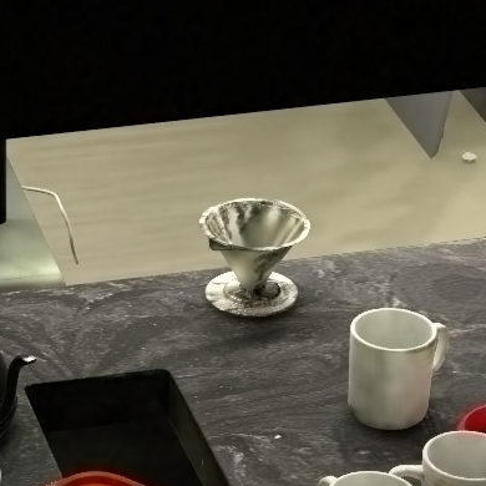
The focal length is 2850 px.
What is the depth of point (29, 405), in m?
2.729
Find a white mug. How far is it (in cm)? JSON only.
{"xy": [378, 338], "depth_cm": 271.8}
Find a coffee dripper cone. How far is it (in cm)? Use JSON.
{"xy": [268, 223], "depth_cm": 290.4}
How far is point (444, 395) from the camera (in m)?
2.741
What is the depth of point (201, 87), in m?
2.119
